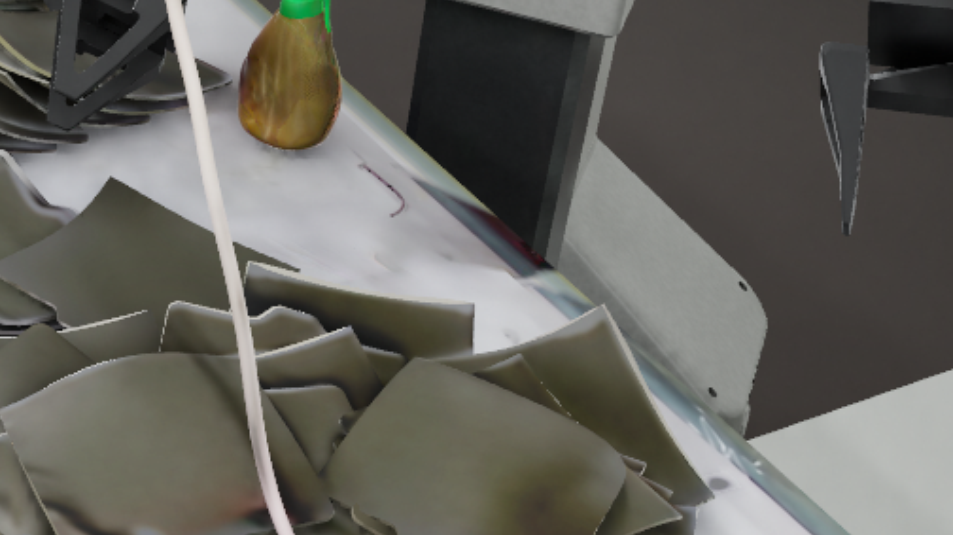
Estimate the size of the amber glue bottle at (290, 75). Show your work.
Physical size ≈ 8.4 cm
Edge pixels: (290, 18), (290, 150)
Size in the image = 150 - 18 = 132 px
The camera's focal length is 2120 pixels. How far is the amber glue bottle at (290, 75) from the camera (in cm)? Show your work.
Depth = focal length × physical size / size in the image = 2120 × 8.4 / 132 = 134.9 cm
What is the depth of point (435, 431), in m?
1.037
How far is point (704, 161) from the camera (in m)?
2.900
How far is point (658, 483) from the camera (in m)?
1.088
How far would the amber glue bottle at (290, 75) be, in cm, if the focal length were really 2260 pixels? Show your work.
Depth = focal length × physical size / size in the image = 2260 × 8.4 / 132 = 143.8 cm
